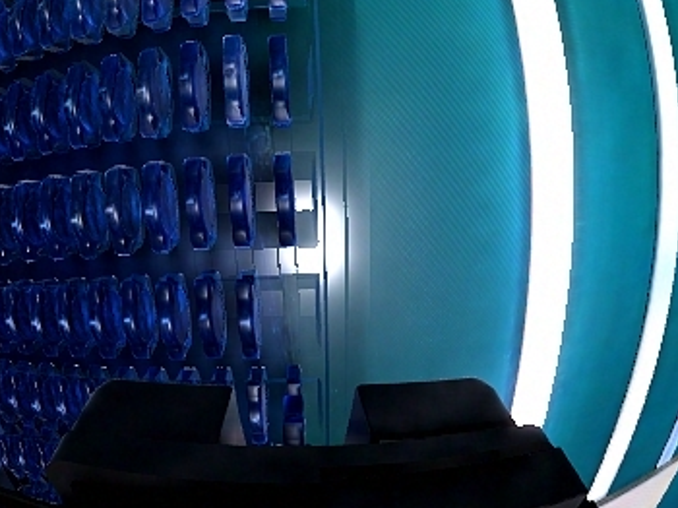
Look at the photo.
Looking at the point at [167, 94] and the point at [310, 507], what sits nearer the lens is the point at [310, 507].
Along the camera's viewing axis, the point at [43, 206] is 0.16 meters out.
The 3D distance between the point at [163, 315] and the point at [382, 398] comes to 0.16 meters.
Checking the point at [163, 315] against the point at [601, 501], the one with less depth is the point at [163, 315].
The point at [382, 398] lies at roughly 0.05 meters from the camera.
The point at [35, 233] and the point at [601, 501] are 0.62 meters apart.
